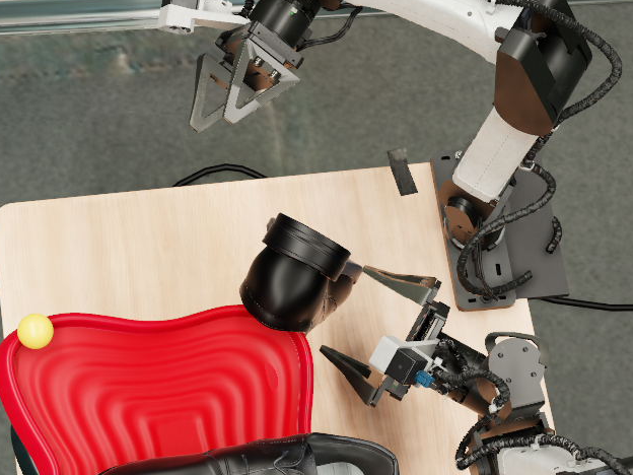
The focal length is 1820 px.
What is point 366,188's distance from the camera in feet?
7.01

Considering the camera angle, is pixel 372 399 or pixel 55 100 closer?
pixel 372 399

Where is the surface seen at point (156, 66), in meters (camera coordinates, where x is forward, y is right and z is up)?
(2.938, -0.259, 0.277)

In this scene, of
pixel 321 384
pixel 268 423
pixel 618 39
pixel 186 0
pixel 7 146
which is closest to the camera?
pixel 268 423

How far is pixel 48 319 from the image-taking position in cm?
156.7

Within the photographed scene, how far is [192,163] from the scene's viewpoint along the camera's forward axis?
2880mm

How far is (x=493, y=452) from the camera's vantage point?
1828 mm

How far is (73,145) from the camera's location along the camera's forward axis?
9.406ft

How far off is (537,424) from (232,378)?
0.38 metres

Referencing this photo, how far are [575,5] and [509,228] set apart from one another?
103.0 centimetres

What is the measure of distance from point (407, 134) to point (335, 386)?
0.97 m

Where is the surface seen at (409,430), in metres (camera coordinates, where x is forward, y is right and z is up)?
(2.029, 0.103, -0.215)

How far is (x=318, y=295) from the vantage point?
66.63 inches

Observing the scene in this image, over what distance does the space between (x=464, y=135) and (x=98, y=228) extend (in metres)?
1.02

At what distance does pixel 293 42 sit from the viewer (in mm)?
1841

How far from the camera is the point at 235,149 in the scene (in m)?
2.90

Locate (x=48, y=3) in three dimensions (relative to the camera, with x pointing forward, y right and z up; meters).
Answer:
(2.918, -0.432, 0.377)

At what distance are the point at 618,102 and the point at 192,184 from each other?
2.379ft

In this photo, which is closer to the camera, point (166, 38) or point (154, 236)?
point (154, 236)

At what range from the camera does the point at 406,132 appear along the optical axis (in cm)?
294.7

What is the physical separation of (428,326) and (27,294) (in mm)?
471

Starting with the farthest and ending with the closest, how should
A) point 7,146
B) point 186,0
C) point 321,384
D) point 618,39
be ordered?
point 618,39 > point 7,146 > point 321,384 > point 186,0

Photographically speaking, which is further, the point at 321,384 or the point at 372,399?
the point at 321,384
